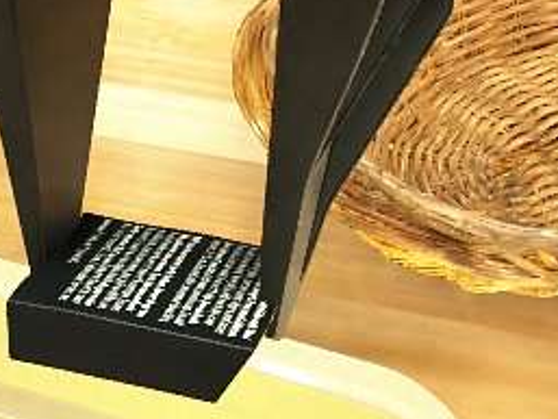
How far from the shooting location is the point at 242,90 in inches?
15.57

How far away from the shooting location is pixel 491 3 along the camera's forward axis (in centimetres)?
48.7

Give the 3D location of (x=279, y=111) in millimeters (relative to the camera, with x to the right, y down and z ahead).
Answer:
(0, -17, 232)

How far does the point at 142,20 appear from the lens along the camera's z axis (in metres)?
0.527

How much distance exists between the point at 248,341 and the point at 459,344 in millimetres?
212

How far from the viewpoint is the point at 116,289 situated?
0.830 feet

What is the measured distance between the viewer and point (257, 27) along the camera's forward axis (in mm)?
415

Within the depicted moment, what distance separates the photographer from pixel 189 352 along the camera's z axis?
242 mm

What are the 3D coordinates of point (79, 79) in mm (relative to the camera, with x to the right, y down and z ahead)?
(-40, -26, 271)

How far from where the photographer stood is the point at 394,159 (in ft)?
1.488

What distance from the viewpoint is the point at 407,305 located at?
1.480 feet

